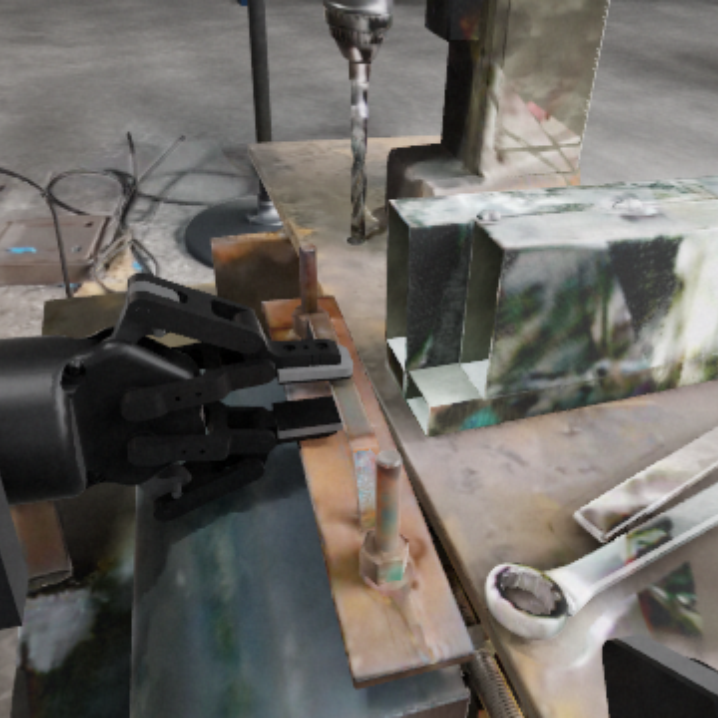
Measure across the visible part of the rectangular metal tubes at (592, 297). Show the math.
Actual size ≈ 13.4 cm
Edge pixels: (583, 185), (601, 402)
Size in the image = √((601 - 583)² + (402 - 185)²) = 218 px
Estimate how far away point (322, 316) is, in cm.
41.7
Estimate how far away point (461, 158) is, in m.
0.616
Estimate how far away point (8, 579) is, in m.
0.279
